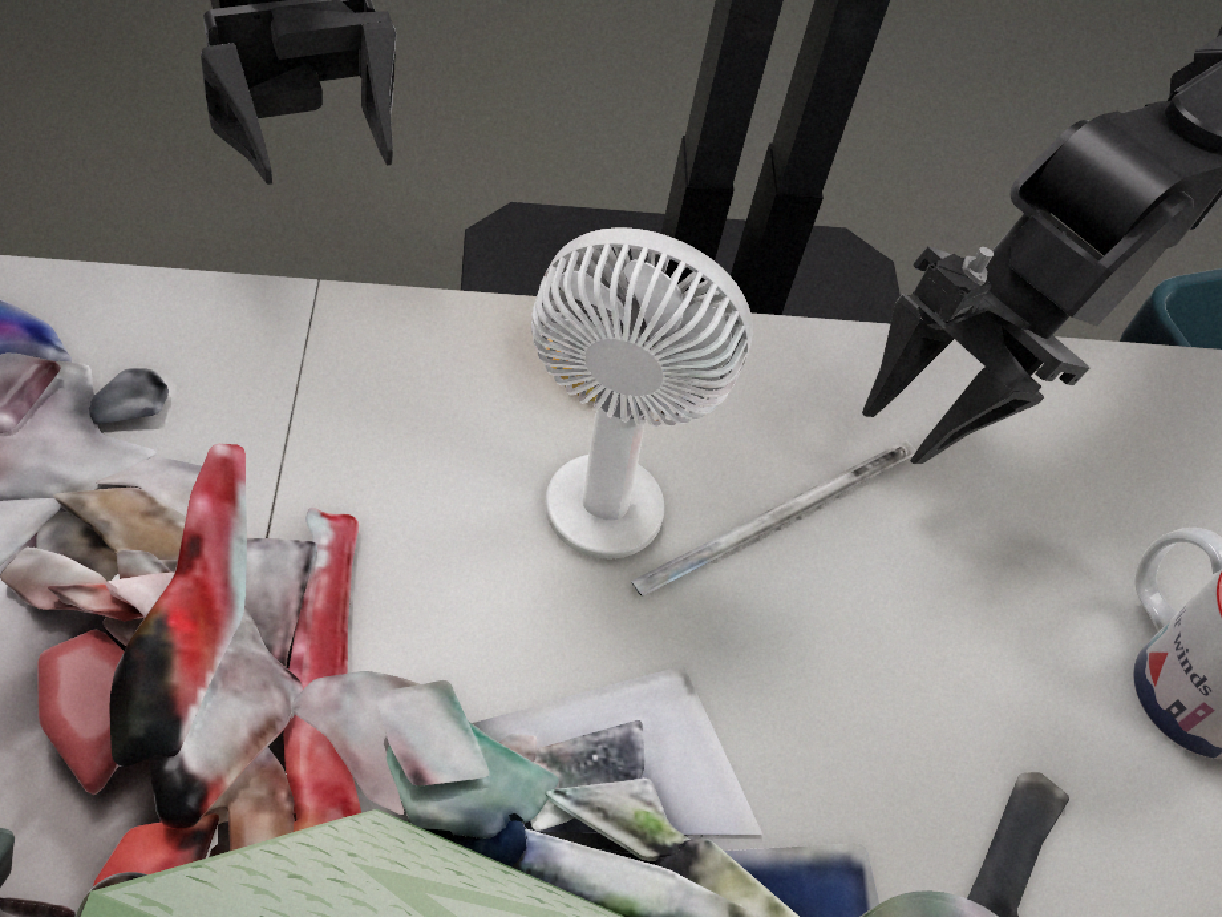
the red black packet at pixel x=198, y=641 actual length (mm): 148
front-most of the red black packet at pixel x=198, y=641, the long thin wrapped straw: red black packet
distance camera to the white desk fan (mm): 721
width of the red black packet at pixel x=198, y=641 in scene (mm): 40
